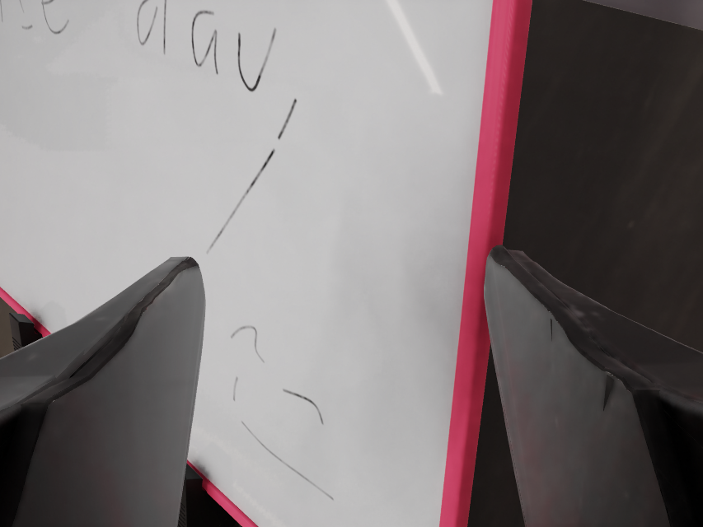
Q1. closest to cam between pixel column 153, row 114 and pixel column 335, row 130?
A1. pixel column 335, row 130

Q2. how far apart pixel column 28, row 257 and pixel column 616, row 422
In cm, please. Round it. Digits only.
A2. 35

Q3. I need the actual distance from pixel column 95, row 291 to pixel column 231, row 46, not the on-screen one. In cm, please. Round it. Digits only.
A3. 16

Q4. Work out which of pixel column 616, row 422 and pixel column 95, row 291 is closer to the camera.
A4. pixel column 616, row 422

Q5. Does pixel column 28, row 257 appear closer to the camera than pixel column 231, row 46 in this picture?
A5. No.

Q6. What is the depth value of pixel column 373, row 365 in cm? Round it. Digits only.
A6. 20

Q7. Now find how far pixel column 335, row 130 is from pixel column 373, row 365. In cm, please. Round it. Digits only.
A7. 6

